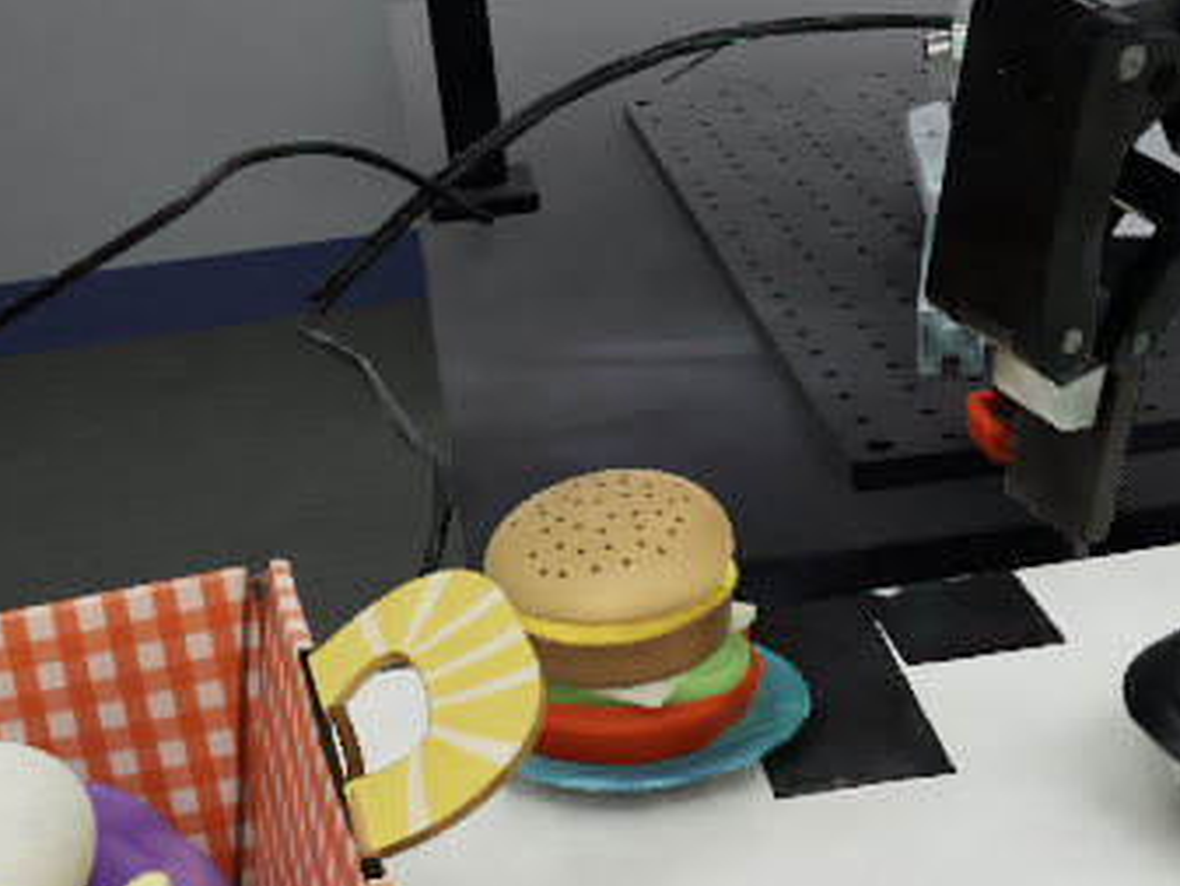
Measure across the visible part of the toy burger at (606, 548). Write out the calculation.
Actual span ≈ 6.6 cm
Endpoints: (486, 548), (730, 548)
Apparent span = 730 - 486 = 244 px
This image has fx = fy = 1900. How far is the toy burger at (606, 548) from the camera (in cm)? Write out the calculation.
Depth = focal length × actual span / apparent span = 1900 × 6.6 / 244 = 51.4 cm
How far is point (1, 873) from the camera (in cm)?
32.8
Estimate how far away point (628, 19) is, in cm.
152.0
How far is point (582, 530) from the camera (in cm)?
50.3
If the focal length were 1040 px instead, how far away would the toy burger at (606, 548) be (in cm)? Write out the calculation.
Depth = focal length × actual span / apparent span = 1040 × 6.6 / 244 = 28.1 cm
